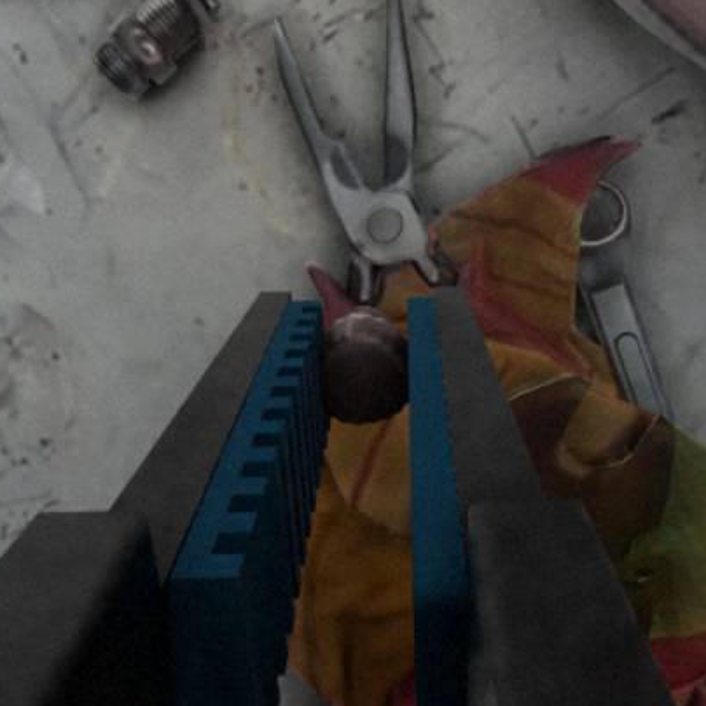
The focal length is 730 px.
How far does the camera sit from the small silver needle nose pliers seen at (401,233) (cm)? 17.0 centimetres
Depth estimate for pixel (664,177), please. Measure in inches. 6.8 inches
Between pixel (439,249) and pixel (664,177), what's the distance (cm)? 5.9 centimetres
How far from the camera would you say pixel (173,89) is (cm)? 17.7 centimetres
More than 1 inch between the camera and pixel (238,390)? Yep
